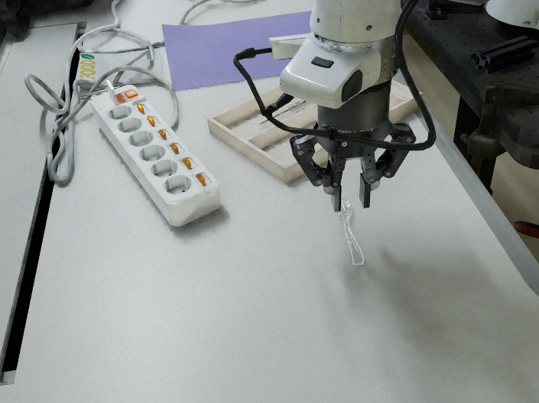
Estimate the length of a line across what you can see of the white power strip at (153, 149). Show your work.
True size ≈ 8.3 cm
Edges: (129, 167), (175, 133)
Apparent size = √((175 − 129)² + (167 − 133)²) = 57 px
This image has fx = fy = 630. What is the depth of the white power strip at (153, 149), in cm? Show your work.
Distance = focal length × true size ÷ apparent size = 630 × 8.3 ÷ 57 = 91.7 cm
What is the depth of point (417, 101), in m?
0.522
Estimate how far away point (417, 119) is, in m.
0.979
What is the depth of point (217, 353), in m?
0.650
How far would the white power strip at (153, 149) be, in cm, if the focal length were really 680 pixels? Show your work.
Distance = focal length × true size ÷ apparent size = 680 × 8.3 ÷ 57 = 99.0 cm
